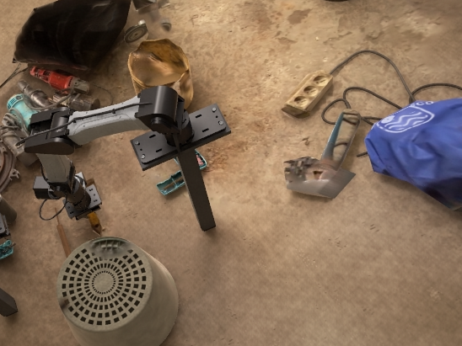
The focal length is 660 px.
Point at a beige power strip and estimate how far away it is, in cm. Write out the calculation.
Location: (319, 80)
Edge pixels: (290, 117), (323, 70)
Size in pixels = √((323 − 290)² + (117 − 70)²) = 57 px
Real size ≈ 17.6 cm
Depth = focal length × real size ÷ size in pixels = 660 × 17.6 ÷ 57 = 203.8 cm
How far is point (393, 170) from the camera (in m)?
1.77
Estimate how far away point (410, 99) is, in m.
1.92
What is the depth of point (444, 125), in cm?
176.0
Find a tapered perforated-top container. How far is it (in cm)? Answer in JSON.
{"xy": [110, 323], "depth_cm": 162.1}
